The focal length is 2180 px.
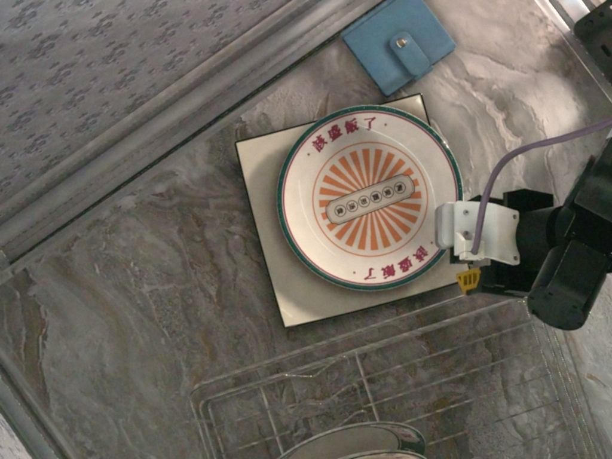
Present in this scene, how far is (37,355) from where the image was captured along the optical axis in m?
2.36

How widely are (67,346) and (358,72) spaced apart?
1.442 ft

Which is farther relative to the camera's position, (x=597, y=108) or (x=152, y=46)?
(x=597, y=108)

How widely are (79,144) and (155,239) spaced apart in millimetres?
146

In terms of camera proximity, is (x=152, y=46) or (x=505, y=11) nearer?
(x=152, y=46)

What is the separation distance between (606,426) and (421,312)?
0.26 m

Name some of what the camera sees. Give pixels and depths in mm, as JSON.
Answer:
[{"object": "white plate", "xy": [375, 210], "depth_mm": 2364}, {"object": "blue rectangular case", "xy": [403, 52], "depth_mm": 2384}, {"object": "wire dish rack", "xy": [448, 323], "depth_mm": 2338}]

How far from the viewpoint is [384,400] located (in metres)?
2.32

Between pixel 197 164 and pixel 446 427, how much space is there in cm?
39.5

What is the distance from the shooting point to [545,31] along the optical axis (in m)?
2.41

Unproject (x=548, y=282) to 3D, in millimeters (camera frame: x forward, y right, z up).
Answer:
(1959, 218, -48)

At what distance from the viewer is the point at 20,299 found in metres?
2.37

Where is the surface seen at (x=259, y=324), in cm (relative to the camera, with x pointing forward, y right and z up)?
(236.7, -5.0, -10.3)

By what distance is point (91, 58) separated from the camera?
6.996 ft

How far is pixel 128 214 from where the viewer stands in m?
2.38

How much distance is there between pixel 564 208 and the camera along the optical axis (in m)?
2.03

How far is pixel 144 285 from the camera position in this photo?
2.37 meters
